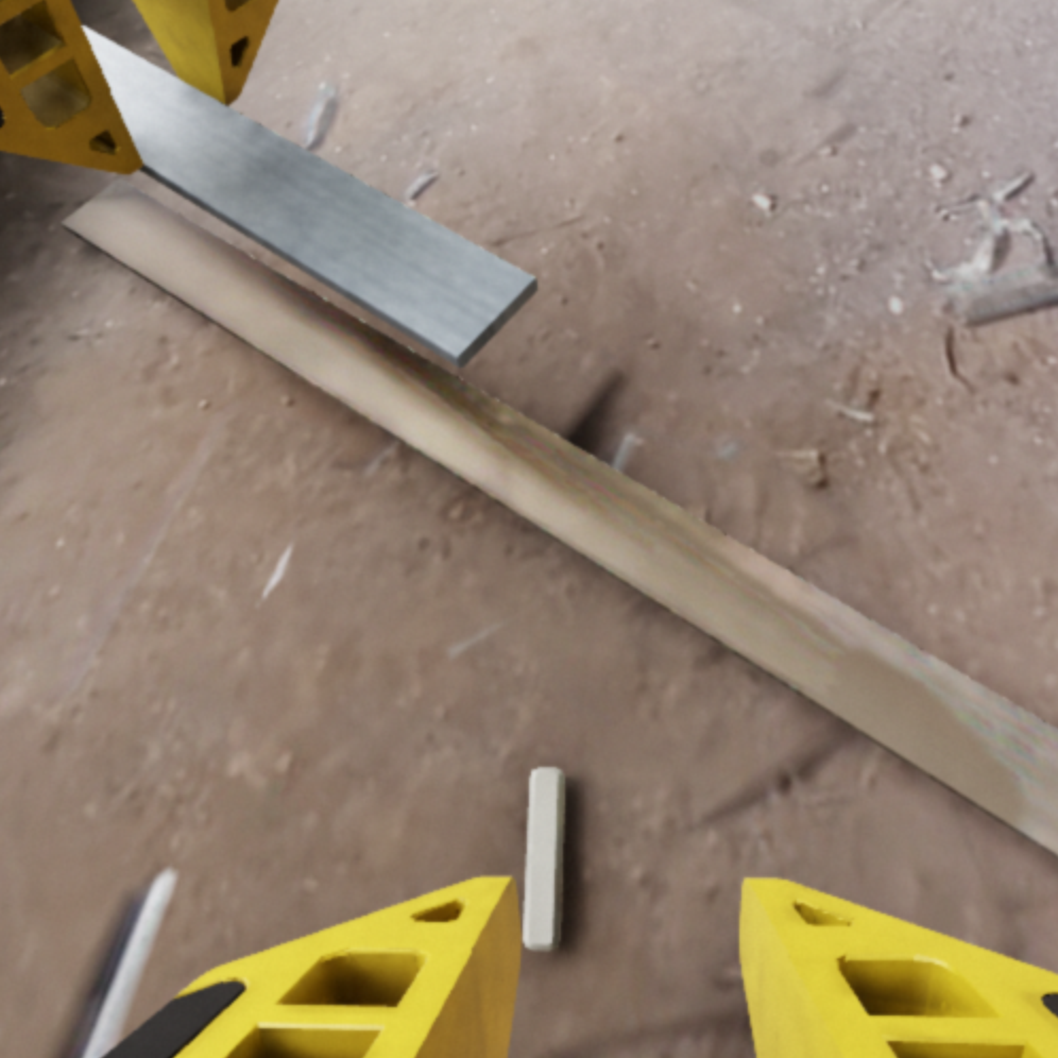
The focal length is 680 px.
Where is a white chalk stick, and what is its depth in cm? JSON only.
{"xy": [544, 827], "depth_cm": 13.9}
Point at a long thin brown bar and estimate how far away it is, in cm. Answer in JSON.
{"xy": [761, 610], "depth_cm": 15.6}
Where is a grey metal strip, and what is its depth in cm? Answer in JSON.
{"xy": [315, 194], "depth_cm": 14.3}
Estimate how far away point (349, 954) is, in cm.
7.1
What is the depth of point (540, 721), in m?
0.153
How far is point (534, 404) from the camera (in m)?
0.184
